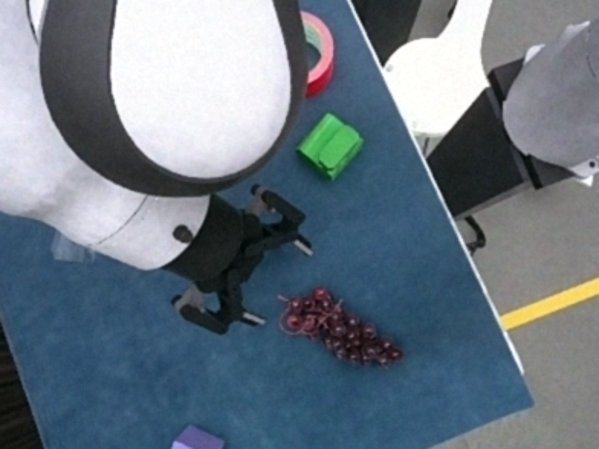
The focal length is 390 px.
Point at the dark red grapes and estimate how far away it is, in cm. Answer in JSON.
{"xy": [336, 344], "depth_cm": 46.7}
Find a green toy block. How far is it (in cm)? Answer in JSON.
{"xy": [335, 145], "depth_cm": 47.9}
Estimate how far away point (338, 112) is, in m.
0.525
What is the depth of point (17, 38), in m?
0.180
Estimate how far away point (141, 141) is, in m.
0.131
